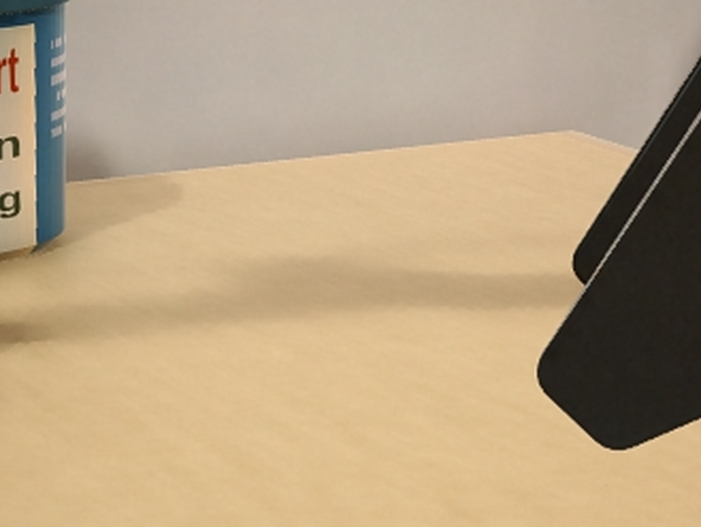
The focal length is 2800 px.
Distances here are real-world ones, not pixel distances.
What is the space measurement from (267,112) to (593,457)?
15.11 inches

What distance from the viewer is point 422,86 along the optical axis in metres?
1.006

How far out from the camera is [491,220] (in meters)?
0.854

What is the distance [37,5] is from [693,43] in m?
0.344

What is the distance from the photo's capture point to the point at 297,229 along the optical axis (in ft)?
2.769

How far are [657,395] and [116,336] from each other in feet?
1.581

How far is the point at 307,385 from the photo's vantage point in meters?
0.674

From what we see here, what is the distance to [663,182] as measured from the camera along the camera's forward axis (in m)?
0.242

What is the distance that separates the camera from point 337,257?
80.8 cm

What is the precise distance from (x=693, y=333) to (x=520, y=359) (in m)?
0.451

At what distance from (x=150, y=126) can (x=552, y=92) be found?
16.3 centimetres

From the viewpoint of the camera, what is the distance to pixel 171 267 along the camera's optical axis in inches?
31.35

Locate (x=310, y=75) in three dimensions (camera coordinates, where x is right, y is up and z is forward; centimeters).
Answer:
(-1.4, 6.6, 98.3)

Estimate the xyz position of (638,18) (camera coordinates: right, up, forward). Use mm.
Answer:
(107, 92, 1045)

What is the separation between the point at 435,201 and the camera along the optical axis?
88.2 centimetres

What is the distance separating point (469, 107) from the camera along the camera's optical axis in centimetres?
101.7

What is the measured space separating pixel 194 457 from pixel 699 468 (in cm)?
11.1

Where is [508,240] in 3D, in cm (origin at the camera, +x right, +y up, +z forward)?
(4.7, 0.7, 82.7)
